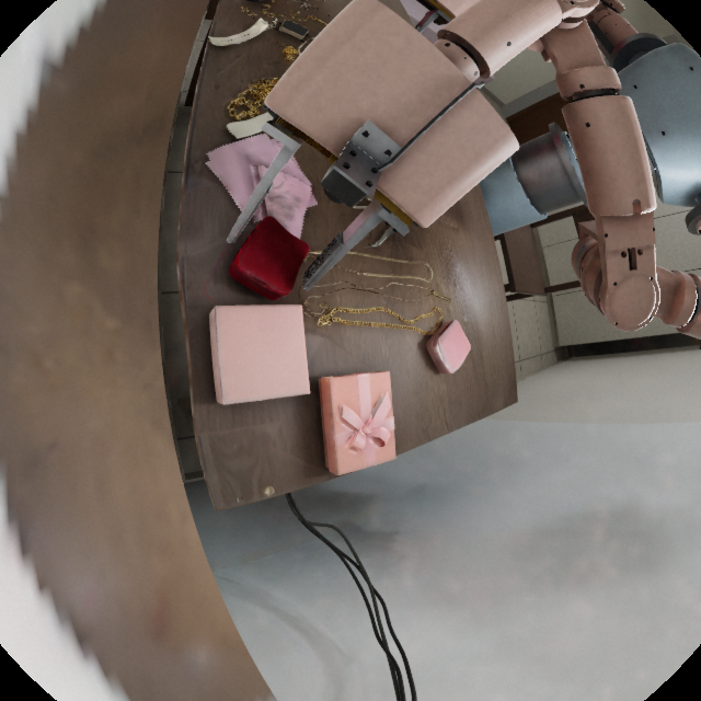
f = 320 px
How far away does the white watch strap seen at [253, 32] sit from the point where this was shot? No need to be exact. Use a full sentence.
The range from the camera to the white watch strap seen at [253, 32] is 10 in.
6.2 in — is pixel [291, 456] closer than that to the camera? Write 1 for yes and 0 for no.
0
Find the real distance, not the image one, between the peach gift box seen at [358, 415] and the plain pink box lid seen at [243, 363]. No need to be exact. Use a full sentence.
The distance separating the peach gift box seen at [358, 415] and the plain pink box lid seen at [243, 363] is roughly 5 in.
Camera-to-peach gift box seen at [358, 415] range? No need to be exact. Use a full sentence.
The camera is separated from the peach gift box seen at [358, 415] by 11 in.
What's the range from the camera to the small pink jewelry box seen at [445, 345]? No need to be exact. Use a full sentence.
Relative to the camera, the small pink jewelry box seen at [445, 345] sits at a depth of 15 in.
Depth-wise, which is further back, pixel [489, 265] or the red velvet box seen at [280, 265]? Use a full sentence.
Measured from the camera, the farther of pixel [489, 265] and the red velvet box seen at [280, 265] is pixel [489, 265].
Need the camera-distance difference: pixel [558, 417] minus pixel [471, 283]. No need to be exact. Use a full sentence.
The distance from the camera to pixel [558, 417] minus the distance to pixel [471, 283] comes out to 18 in.
